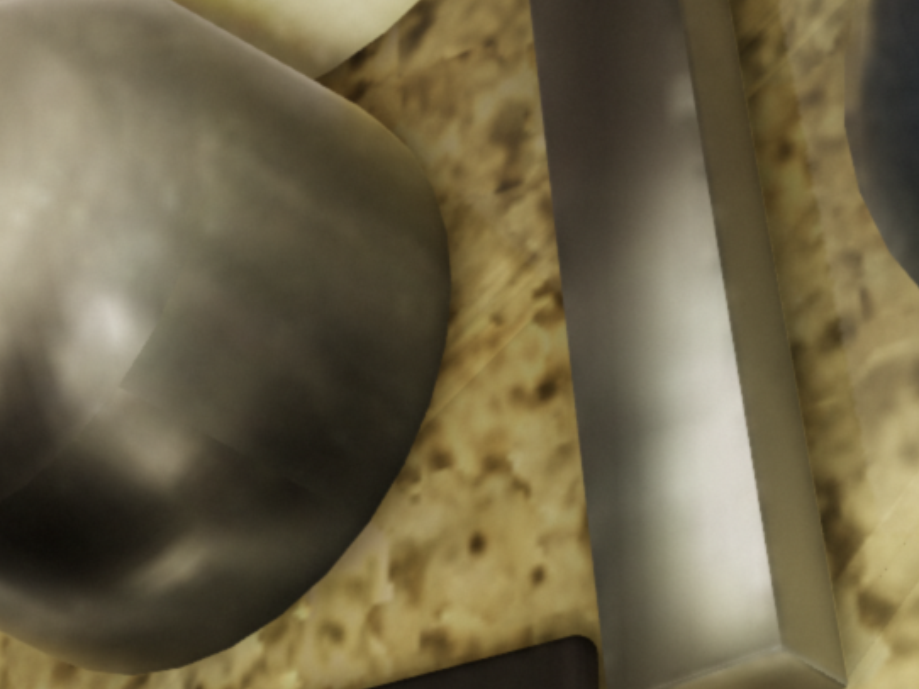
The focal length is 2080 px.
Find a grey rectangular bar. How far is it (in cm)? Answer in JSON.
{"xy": [757, 572], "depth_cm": 29.9}
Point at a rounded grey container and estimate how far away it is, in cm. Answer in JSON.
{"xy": [187, 416], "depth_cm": 33.8}
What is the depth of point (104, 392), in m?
0.33
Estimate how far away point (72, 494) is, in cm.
33.5
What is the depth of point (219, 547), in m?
0.35
